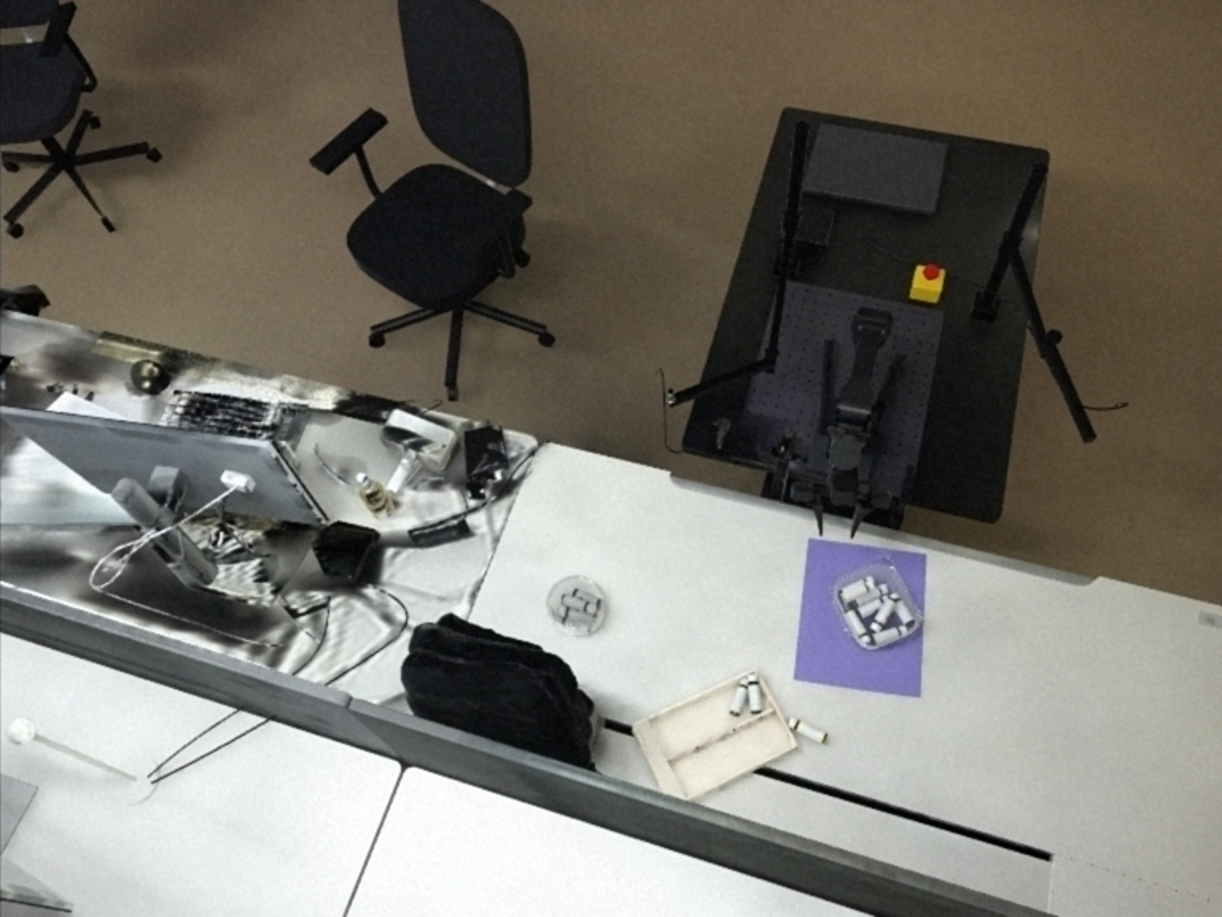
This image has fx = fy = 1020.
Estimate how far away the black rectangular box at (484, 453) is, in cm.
247.7
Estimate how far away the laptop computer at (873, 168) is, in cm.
267.8
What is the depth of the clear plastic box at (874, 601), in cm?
213.3
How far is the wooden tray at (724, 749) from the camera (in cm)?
208.3
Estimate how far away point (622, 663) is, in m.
2.19
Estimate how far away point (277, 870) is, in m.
2.04
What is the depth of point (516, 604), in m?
2.28
